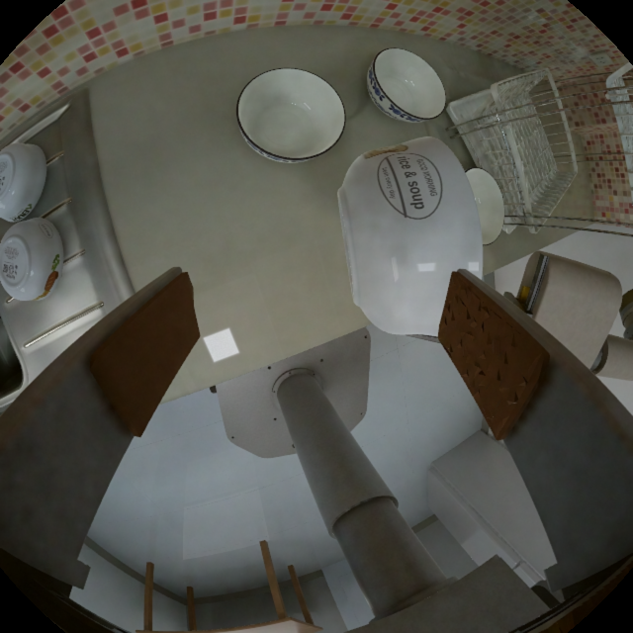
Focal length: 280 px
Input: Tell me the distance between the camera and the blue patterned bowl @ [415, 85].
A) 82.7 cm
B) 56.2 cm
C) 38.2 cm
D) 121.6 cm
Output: C
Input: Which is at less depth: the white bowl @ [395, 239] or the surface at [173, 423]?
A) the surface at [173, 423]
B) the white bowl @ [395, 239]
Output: B
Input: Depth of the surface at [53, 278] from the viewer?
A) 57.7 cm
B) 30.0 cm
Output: B
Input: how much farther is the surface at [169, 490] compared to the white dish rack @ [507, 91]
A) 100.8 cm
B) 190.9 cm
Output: A
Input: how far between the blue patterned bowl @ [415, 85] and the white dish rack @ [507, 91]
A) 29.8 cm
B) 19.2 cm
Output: B
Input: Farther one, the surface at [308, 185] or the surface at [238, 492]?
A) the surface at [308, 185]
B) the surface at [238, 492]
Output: B
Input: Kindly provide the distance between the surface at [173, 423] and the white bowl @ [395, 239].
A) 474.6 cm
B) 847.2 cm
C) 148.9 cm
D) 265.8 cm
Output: C
